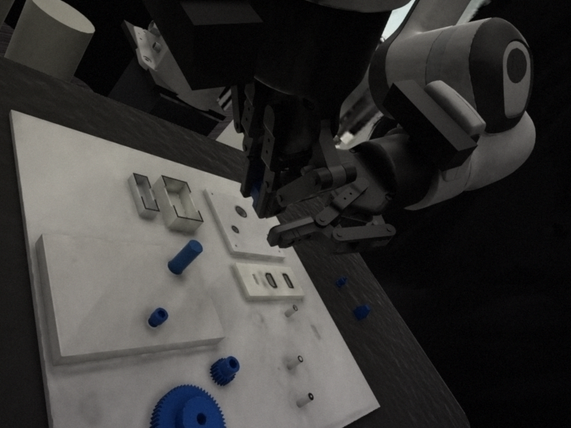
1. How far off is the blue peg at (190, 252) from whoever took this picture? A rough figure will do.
0.36 m
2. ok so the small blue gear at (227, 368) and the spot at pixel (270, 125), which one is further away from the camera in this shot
the small blue gear at (227, 368)
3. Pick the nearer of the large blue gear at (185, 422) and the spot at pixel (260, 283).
the large blue gear at (185, 422)
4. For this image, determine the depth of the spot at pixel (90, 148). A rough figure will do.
0.43 m
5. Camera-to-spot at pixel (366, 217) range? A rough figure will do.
0.36 m
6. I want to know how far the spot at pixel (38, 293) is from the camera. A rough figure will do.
0.28 m
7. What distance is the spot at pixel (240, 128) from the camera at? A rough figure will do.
0.28 m
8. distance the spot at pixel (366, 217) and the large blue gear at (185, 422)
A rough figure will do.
0.22 m
